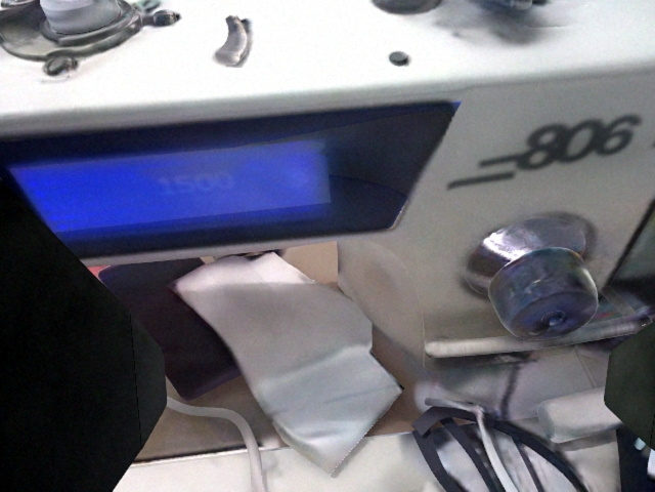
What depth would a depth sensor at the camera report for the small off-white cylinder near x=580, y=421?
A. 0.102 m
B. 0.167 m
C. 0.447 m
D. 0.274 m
D. 0.274 m

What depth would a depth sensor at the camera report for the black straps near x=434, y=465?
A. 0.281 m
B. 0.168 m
A. 0.281 m

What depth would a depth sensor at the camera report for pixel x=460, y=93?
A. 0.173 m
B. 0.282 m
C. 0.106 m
A. 0.173 m

